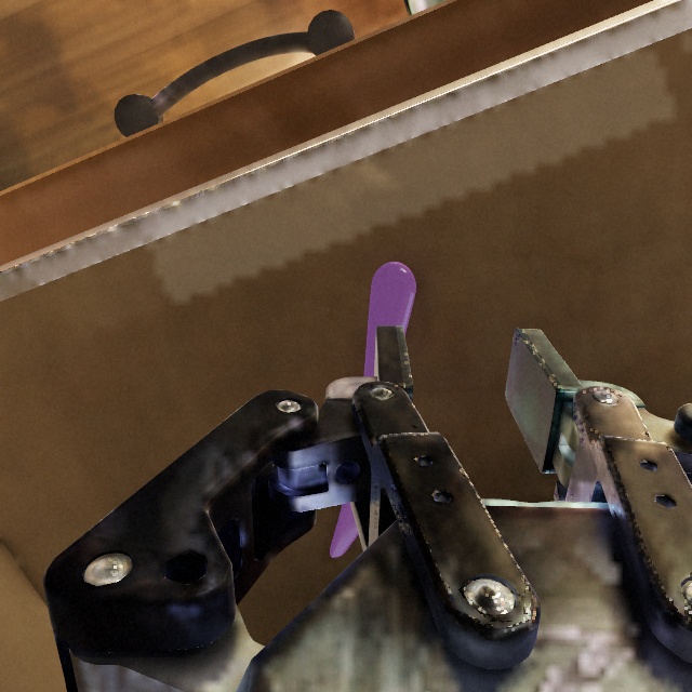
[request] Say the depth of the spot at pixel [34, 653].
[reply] approx. 0.365 m
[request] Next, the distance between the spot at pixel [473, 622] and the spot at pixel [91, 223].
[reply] approx. 0.163 m
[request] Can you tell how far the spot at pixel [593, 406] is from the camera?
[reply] approx. 0.122 m
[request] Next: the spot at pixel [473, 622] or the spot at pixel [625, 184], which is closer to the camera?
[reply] the spot at pixel [473, 622]
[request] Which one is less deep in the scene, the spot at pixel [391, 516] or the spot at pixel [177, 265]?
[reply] the spot at pixel [391, 516]
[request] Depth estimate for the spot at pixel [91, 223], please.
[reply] approx. 0.187 m
